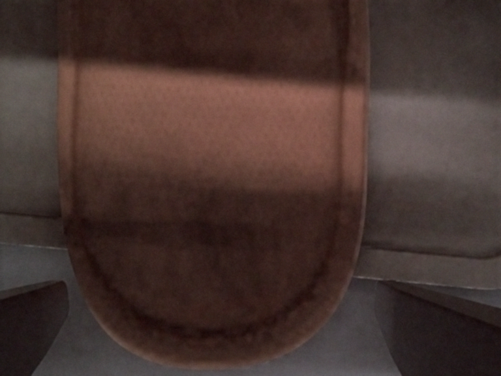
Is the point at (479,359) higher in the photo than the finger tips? no
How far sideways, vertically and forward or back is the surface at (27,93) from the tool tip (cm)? left 6.8 centimetres, up 5.3 centimetres, forward 3.9 centimetres
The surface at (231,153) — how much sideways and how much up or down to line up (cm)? right 0.3 centimetres, up 3.8 centimetres
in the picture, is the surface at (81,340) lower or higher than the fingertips lower
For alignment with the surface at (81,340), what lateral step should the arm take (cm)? left 4.9 centimetres
